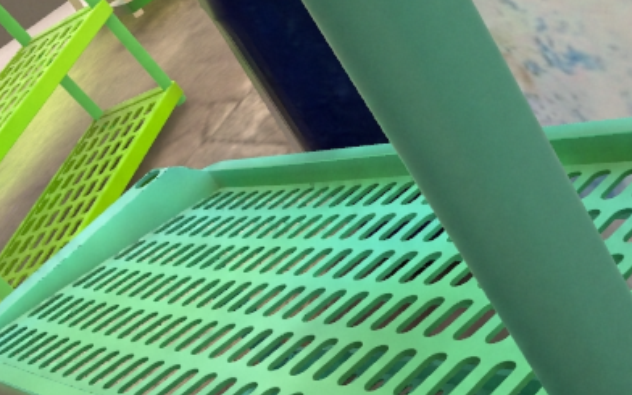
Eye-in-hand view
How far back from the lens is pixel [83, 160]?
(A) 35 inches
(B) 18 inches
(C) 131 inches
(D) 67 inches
D

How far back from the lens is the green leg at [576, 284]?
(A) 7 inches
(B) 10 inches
A

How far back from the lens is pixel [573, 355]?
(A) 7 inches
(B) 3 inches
A

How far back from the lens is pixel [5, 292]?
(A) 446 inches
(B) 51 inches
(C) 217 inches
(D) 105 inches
B

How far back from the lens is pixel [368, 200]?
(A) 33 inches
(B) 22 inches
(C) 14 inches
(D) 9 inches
B

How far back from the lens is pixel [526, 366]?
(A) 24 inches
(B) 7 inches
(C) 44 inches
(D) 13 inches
D

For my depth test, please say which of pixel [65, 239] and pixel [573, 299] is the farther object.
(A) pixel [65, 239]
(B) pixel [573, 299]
A

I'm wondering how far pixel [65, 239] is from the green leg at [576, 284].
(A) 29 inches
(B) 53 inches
B

